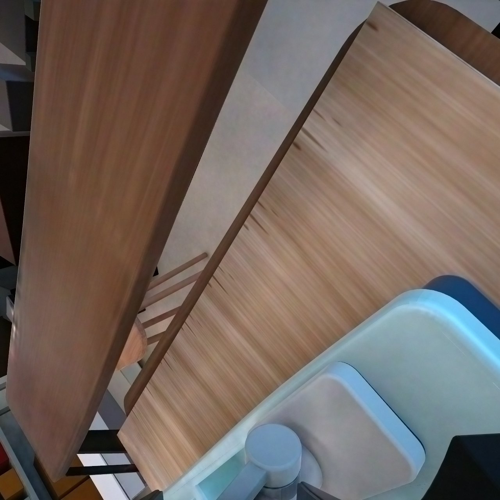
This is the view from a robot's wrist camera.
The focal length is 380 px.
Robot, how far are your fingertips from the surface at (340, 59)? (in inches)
I estimate 8.9 in.
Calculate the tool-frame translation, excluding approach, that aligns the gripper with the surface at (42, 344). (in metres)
Aligning the claw with the surface at (42, 344) in the end effector's frame takes 0.189 m to the left and 0.083 m down.
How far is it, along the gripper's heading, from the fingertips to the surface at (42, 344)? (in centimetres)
Approx. 24.4 cm.
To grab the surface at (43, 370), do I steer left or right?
Looks like left.
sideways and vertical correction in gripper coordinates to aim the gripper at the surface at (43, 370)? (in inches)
You'd move 7.9 in to the left and 4.9 in down.
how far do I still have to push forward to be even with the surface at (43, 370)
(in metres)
Something like 0.257 m.
